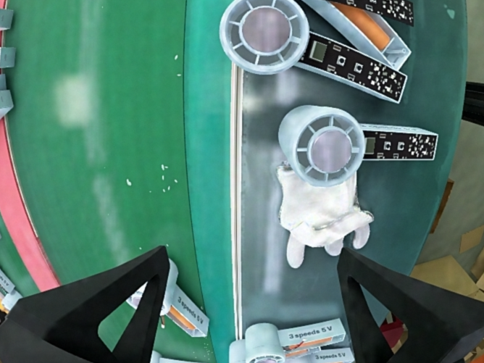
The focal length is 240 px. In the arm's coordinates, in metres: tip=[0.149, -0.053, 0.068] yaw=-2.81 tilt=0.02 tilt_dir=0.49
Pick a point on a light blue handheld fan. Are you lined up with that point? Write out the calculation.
Light blue handheld fan: at (332, 135)
Spot straight below the gripper: (256, 167)
Error right in the image: about 0.050 m
Error up in the image: about 0.047 m
Image right, in the arm's axes = (cos(yaw), sin(yaw)) = (cos(-2.81), sin(-2.81)) = (-0.946, -0.326)
Image up, in the arm's axes = (-sin(yaw), cos(yaw)) = (0.326, -0.946)
Move = error right * image right + error up * image up = 0.050 * (-0.946, -0.326) + 0.047 * (0.326, -0.946) = (-0.032, -0.061) m
New position = tip + move = (0.149, -0.053) + (-0.032, -0.061) = (0.117, -0.114) m
Distance to move = sqrt((-0.032)^2 + (-0.061)^2) = 0.069 m
Lined up (within 0.02 m)? 0.069 >= 0.02, so no
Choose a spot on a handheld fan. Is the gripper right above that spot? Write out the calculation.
Handheld fan: at (262, 343)
Spot straight below the gripper: (256, 167)
Error right in the image: about 0.011 m
Error up in the image: about -0.246 m
Image right, in the arm's axes = (cos(yaw), sin(yaw)) = (cos(-2.81), sin(-2.81)) = (-0.946, -0.326)
Image up, in the arm's axes = (-sin(yaw), cos(yaw)) = (0.326, -0.946)
Move = error right * image right + error up * image up = 0.011 * (-0.946, -0.326) + (-0.246) * (0.326, -0.946) = (-0.091, 0.229) m
New position = tip + move = (0.149, -0.053) + (-0.091, 0.229) = (0.058, 0.176) m
Distance to move = sqrt((-0.091)^2 + 0.229^2) = 0.246 m
Lined up (within 0.02 m)? 0.246 >= 0.02, so no
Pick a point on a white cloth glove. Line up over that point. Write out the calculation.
White cloth glove: at (319, 209)
Spot straight below the gripper: (256, 167)
Error right in the image: about 0.062 m
Error up in the image: about -0.037 m
Image right, in the arm's axes = (cos(yaw), sin(yaw)) = (cos(-2.81), sin(-2.81)) = (-0.946, -0.326)
Image up, in the arm's axes = (-sin(yaw), cos(yaw)) = (0.326, -0.946)
Move = error right * image right + error up * image up = 0.062 * (-0.946, -0.326) + (-0.037) * (0.326, -0.946) = (-0.071, 0.015) m
New position = tip + move = (0.149, -0.053) + (-0.071, 0.015) = (0.078, -0.038) m
Distance to move = sqrt((-0.071)^2 + 0.015^2) = 0.073 m
Lined up before the move (within 0.02 m)? 0.073 >= 0.02, so no
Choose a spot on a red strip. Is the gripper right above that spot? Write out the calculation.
Red strip: at (1, 147)
Spot straight below the gripper: (256, 167)
Error right in the image: about -0.385 m
Error up in the image: about 0.032 m
Image right, in the arm's axes = (cos(yaw), sin(yaw)) = (cos(-2.81), sin(-2.81)) = (-0.946, -0.326)
Image up, in the arm's axes = (-sin(yaw), cos(yaw)) = (0.326, -0.946)
Move = error right * image right + error up * image up = -0.385 * (-0.946, -0.326) + 0.032 * (0.326, -0.946) = (0.375, 0.095) m
New position = tip + move = (0.149, -0.053) + (0.375, 0.095) = (0.524, 0.042) m
Distance to move = sqrt(0.375^2 + 0.095^2) = 0.387 m
Lined up (within 0.02 m)? 0.387 >= 0.02, so no
